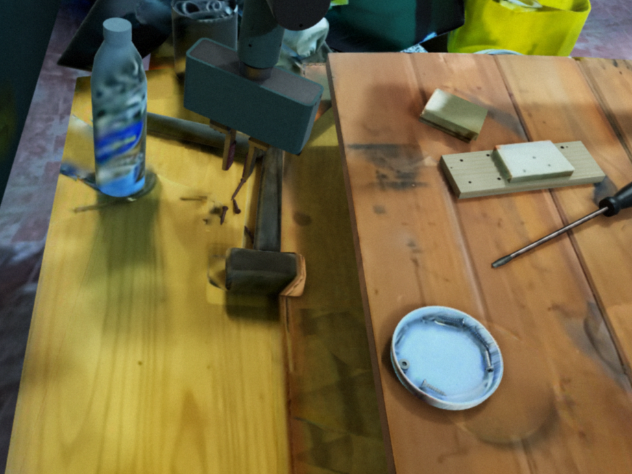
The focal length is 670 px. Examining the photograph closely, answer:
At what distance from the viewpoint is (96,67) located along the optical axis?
2.420 feet

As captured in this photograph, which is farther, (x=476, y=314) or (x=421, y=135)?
(x=421, y=135)

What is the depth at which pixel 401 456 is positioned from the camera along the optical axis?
1.797 feet

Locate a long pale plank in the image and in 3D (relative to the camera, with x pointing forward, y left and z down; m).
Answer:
(488,181), at (0.746, -0.188, -0.061)

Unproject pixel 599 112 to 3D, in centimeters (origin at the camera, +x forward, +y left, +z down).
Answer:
(86.7, -35.6, -15.7)

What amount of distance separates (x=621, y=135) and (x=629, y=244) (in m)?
0.179

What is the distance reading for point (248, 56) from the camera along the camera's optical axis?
0.704 meters

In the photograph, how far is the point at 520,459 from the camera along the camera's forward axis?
1.835 ft

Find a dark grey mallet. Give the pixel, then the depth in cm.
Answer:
(267, 277), 77.1 cm

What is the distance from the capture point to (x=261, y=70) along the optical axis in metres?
0.721

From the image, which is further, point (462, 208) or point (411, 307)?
point (462, 208)

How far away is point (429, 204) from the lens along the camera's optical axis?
0.730 meters

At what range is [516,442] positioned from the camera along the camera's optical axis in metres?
0.568

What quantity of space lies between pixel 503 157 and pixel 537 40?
1.305 ft

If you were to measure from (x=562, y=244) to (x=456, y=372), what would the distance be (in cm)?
20.8

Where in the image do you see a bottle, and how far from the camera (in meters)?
(116, 120), 0.770 meters

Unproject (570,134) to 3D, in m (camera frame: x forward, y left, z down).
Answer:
(0.832, -0.307, -0.124)

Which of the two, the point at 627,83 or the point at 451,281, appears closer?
the point at 451,281

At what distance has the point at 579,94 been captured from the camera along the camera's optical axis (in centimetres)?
88.6

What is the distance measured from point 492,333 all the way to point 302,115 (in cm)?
30.1
